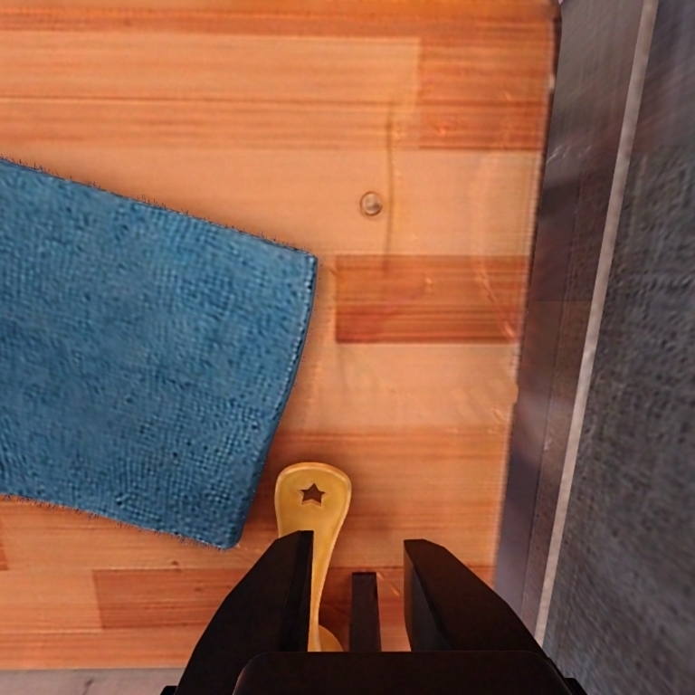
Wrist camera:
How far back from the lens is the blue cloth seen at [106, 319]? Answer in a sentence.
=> It's 8 cm away.
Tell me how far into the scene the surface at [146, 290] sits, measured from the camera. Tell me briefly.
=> Maybe 8 cm.
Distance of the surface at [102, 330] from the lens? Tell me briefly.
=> Looks like 9 cm.
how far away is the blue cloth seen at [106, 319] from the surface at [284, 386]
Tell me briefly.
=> Straight line: 6 cm.
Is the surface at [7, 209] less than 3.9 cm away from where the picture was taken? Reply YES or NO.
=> NO
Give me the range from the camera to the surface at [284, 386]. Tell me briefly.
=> Maybe 9 cm.
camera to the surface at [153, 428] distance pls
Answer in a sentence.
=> I'd estimate 9 cm.
